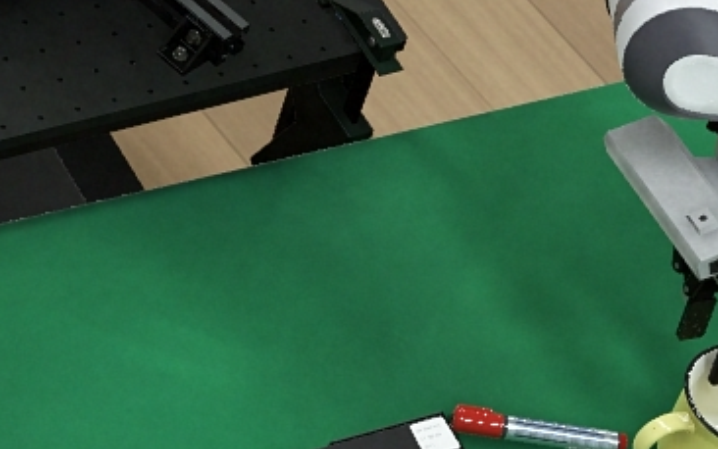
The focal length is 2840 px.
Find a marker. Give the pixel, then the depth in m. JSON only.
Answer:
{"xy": [512, 430], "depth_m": 2.011}

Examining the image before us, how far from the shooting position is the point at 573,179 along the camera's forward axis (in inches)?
86.87

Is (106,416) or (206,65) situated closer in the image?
(106,416)

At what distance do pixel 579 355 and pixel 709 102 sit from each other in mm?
347

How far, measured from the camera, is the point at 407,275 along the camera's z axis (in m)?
2.10

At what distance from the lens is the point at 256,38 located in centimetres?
216.6

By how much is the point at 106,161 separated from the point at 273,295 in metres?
0.83

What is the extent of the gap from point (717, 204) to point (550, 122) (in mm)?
405

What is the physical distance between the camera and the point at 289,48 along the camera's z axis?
2.17 meters

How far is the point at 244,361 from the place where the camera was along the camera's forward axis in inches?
79.20

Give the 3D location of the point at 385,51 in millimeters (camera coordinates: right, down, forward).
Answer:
(20, -130, 2153)

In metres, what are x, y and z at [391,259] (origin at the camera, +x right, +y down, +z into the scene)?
(0.024, 0.026, 2.107)

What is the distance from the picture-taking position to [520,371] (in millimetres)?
2067

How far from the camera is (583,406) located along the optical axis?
2060mm

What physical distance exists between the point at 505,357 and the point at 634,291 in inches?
5.28

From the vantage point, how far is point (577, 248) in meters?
2.16
